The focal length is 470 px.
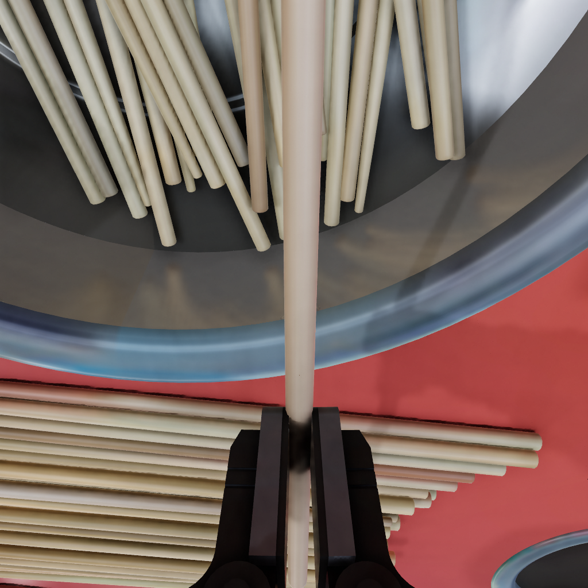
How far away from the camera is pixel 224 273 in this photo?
209mm

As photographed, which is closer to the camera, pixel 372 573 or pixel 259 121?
pixel 372 573

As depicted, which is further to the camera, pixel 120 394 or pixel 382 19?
pixel 120 394

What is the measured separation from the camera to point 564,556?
28.5 cm

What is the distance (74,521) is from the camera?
228 millimetres

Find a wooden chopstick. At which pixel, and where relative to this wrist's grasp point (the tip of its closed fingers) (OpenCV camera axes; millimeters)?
(308,156), offset (1, -61, -42)

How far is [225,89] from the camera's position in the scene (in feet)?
0.593

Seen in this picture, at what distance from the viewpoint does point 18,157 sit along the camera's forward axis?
7.76 inches

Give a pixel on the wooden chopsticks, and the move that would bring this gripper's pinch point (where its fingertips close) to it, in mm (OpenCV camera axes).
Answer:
(339, 51), offset (15, -125, 48)

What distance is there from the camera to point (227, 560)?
89mm

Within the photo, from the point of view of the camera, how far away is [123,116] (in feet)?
0.601

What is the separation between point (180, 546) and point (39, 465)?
8.7 cm

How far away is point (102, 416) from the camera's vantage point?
0.624ft

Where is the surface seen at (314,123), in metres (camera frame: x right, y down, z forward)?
(0.003, -0.026, 0.071)

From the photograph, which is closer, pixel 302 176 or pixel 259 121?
pixel 302 176

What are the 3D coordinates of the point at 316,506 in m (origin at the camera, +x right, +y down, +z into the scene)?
(0.005, 0.044, 0.096)

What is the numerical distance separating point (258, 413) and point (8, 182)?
5.84 inches

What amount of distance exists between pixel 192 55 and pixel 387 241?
0.324 ft

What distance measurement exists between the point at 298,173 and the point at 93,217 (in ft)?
0.547
